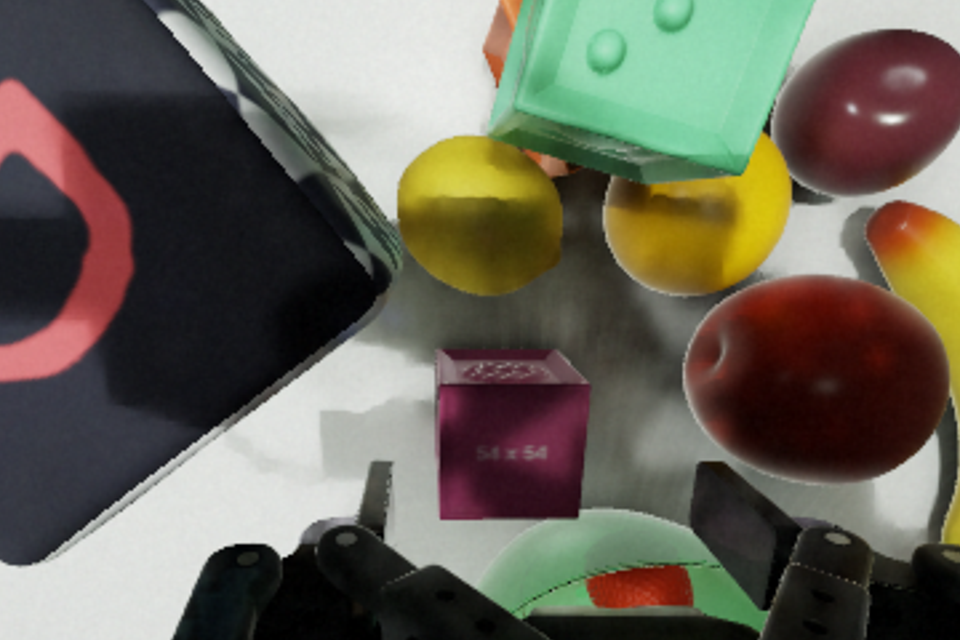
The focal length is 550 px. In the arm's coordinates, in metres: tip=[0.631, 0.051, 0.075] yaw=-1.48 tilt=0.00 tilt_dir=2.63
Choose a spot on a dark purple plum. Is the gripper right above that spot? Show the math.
Dark purple plum: at (846, 100)
Where the gripper would land: (518, 434)
Error right in the picture ≈ 0.099 m
Error up in the picture ≈ 0.110 m
Picture right, in the arm's axes = (cos(yaw), sin(yaw)) = (cos(-1.48), sin(-1.48)) = (0.091, -0.996)
Picture up, in the arm's axes = (-sin(yaw), cos(yaw)) = (0.996, 0.091)
Move = error right × picture right + error up × picture up = 0.099 × (0.091, -0.996) + 0.110 × (0.996, 0.091) = (0.119, -0.089) m
Target = tip + move = (0.631, 0.051) + (0.119, -0.089) = (0.750, -0.038) m
Distance to move = √(0.119² + (-0.089)²) = 0.149 m
Lined up (within 0.02 m)? 0.149 ≥ 0.02, so no
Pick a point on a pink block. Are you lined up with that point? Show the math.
Pink block: at (540, 425)
Where the gripper would land: (518, 434)
Error right in the picture ≈ 0.007 m
Error up in the picture ≈ 0.003 m
Picture right, in the arm's axes = (cos(yaw), sin(yaw)) = (cos(-1.48), sin(-1.48)) = (0.091, -0.996)
Picture up, in the arm's axes = (-sin(yaw), cos(yaw)) = (0.996, 0.091)
Move = error right × picture right + error up × picture up = 0.007 × (0.091, -0.996) + 0.003 × (0.996, 0.091) = (0.004, -0.007) m
Target = tip + move = (0.631, 0.051) + (0.004, -0.007) = (0.635, 0.044) m
Distance to move = √(0.004² + (-0.007)²) = 0.008 m
Lined up (within 0.02 m)? 0.008 < 0.02, so yes
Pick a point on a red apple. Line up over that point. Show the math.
Red apple: at (806, 348)
Where the gripper would land: (518, 434)
Error right in the picture ≈ 0.087 m
Error up in the picture ≈ 0.035 m
Picture right, in the arm's axes = (cos(yaw), sin(yaw)) = (cos(-1.48), sin(-1.48)) = (0.091, -0.996)
Picture up, in the arm's axes = (-sin(yaw), cos(yaw)) = (0.996, 0.091)
Move = error right × picture right + error up × picture up = 0.087 × (0.091, -0.996) + 0.035 × (0.996, 0.091) = (0.043, -0.083) m
Target = tip + move = (0.631, 0.051) + (0.043, -0.083) = (0.674, -0.032) m
Distance to move = √(0.043² + (-0.083)²) = 0.093 m
Lined up to begin with (within 0.02 m)? 0.093 ≥ 0.02, so no
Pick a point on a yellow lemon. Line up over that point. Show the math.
Yellow lemon: at (494, 225)
Where the gripper would land: (518, 434)
Error right in the picture ≈ -0.013 m
Error up in the picture ≈ 0.071 m
Picture right, in the arm's axes = (cos(yaw), sin(yaw)) = (cos(-1.48), sin(-1.48)) = (0.091, -0.996)
Picture up, in the arm's axes = (-sin(yaw), cos(yaw)) = (0.996, 0.091)
Move = error right × picture right + error up × picture up = -0.013 × (0.091, -0.996) + 0.071 × (0.996, 0.091) = (0.070, 0.019) m
Target = tip + move = (0.631, 0.051) + (0.070, 0.019) = (0.701, 0.070) m
Distance to move = √(0.070² + 0.019²) = 0.073 m
Lined up to begin with (within 0.02 m)? 0.073 ≥ 0.02, so no
